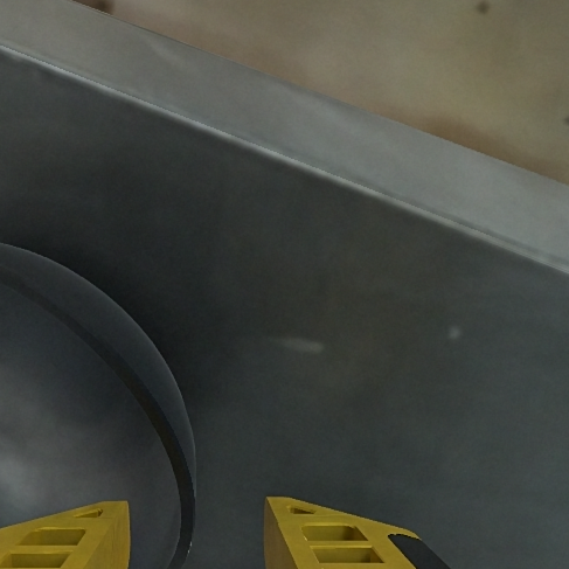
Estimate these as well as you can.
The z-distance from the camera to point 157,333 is 18 cm.
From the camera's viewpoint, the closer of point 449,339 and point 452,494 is point 449,339.
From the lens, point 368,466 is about 18 cm away.
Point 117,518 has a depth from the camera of 14 cm.
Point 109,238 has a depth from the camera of 16 cm.
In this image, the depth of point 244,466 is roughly 19 cm.
